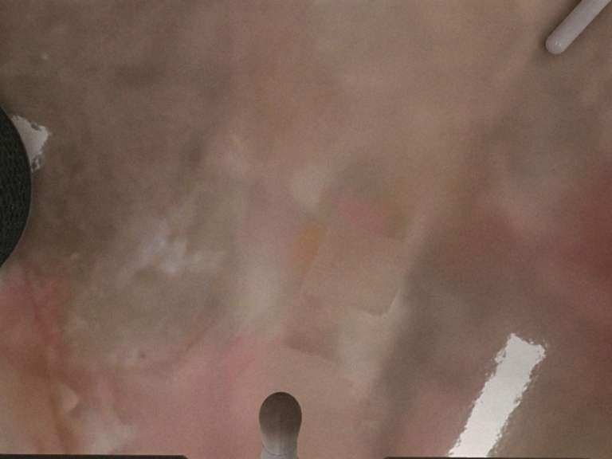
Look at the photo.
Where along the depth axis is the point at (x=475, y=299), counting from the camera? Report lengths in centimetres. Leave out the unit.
20.6
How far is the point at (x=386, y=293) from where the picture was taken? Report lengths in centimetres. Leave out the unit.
20.5
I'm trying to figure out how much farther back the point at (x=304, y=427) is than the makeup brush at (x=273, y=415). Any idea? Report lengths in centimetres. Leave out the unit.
9.0
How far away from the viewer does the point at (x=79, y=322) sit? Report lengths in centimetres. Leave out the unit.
20.3
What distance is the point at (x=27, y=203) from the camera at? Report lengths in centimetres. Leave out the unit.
19.3
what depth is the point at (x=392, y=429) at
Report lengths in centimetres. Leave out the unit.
21.1
